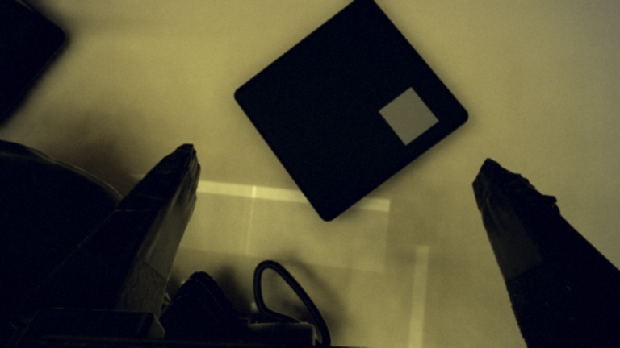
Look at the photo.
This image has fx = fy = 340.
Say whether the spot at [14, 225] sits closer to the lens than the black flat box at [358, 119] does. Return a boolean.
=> True
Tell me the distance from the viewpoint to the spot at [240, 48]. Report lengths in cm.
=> About 21.5 centimetres
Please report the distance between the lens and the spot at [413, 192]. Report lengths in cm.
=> About 19.6 centimetres
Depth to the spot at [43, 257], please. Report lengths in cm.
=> About 12.8 centimetres
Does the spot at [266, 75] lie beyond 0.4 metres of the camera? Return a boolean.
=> False
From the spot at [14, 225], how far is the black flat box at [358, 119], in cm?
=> About 15.7 centimetres
